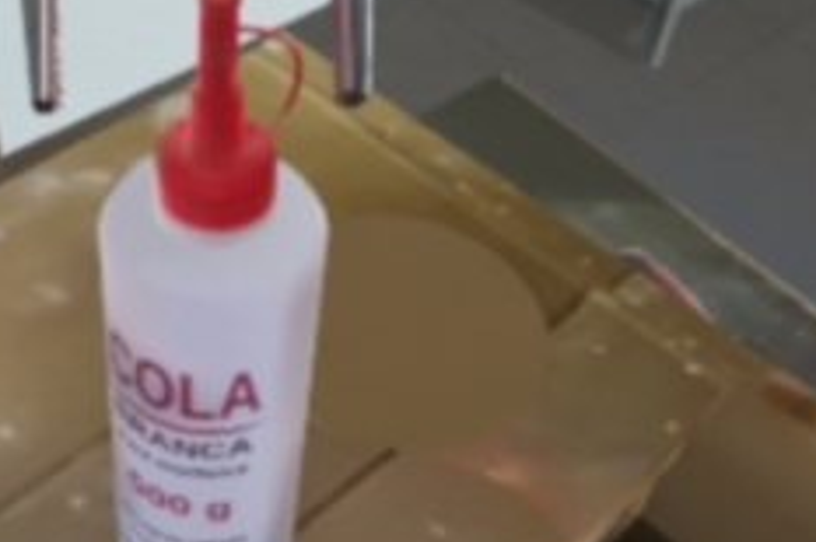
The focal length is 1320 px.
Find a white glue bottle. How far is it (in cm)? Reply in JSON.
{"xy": [173, 319], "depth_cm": 33.3}
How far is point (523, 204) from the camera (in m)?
0.597
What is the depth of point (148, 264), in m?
0.333
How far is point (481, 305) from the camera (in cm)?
56.0
